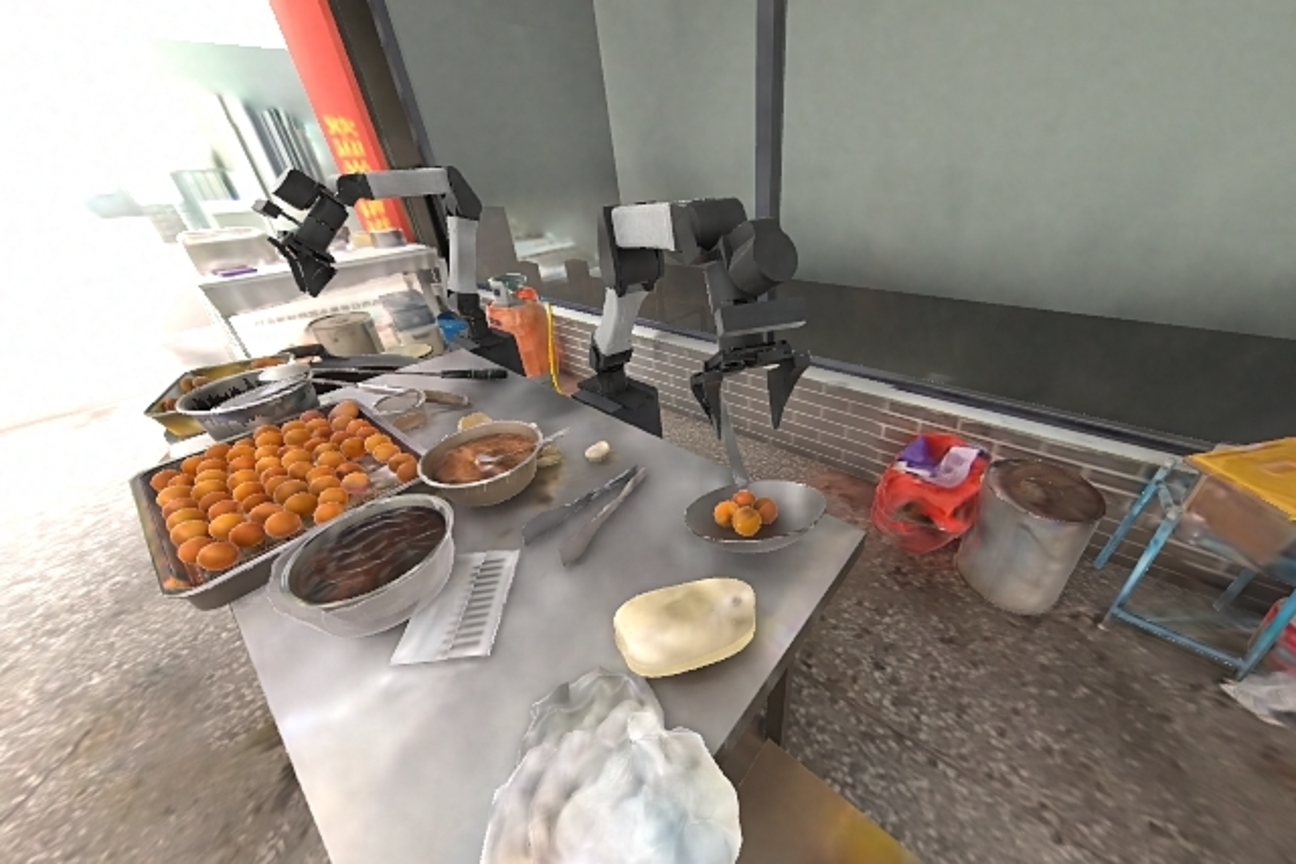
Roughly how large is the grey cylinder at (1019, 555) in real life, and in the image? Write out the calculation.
Real size ≈ 47.6 cm
Edges: (999, 606), (1055, 465)
Size in pixels = √((1055 - 999)² + (606 - 465)²) = 152 px
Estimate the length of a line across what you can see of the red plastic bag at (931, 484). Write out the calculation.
Real size ≈ 45.4 cm
Edges: (909, 552), (948, 433)
Size in pixels = √((948 - 909)² + (552 - 433)²) = 125 px
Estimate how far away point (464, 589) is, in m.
0.586
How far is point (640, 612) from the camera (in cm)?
47.3
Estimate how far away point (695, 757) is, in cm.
39.0
